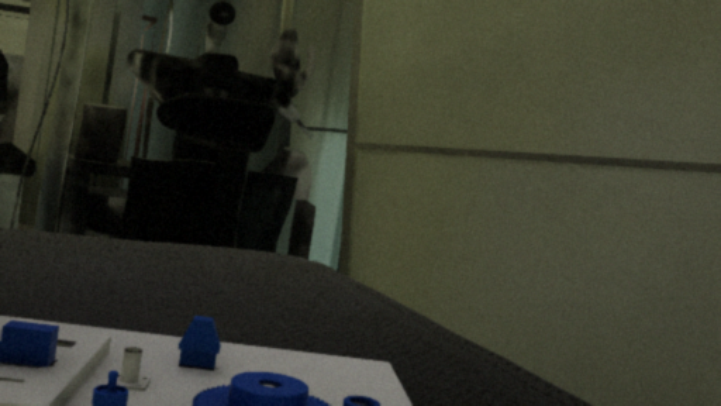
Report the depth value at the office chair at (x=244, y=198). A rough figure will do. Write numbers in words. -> seven feet
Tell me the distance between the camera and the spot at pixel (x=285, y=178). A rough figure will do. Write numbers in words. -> seven feet
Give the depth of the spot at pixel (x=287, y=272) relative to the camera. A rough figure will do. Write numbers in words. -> three feet
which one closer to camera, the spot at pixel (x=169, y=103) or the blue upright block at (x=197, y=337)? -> the blue upright block at (x=197, y=337)
